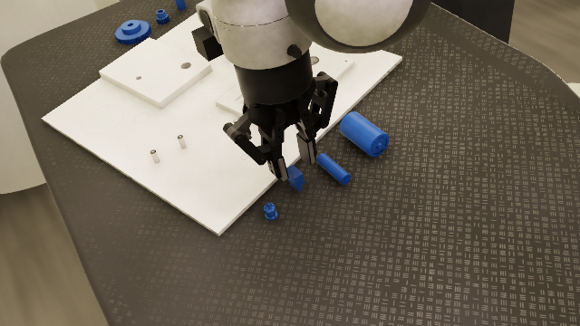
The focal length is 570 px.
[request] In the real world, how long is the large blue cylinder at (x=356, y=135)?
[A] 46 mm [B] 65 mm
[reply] B
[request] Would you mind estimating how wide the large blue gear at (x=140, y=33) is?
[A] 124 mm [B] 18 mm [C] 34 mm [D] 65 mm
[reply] D
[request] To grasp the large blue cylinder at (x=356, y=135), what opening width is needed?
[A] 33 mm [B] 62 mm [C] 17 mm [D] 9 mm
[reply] A
